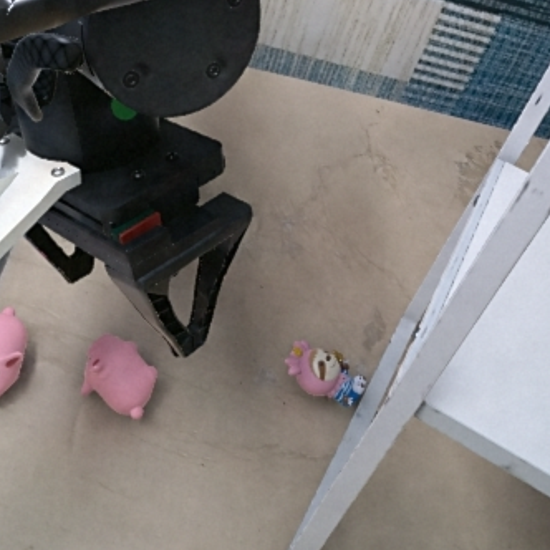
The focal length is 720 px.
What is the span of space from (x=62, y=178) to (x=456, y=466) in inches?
12.34

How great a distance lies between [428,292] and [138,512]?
236mm

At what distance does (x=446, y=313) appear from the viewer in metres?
0.255

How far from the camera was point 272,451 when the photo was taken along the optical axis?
1.474 ft

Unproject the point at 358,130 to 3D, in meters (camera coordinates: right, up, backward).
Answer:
(0.084, 0.145, -0.704)

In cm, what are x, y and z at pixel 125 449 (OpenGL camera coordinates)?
(-8.1, -9.3, -42.8)

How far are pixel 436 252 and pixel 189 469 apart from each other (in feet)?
0.932

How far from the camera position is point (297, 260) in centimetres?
55.9

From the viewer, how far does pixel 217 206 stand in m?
0.326

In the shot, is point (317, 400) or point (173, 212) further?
point (317, 400)

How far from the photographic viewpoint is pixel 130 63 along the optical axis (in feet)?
0.673

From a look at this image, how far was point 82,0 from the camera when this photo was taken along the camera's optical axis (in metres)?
0.167

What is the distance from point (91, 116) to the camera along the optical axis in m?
0.286

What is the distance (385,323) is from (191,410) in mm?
161

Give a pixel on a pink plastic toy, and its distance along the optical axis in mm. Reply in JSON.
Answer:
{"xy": [135, 381], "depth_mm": 425}

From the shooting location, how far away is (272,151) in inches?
25.30
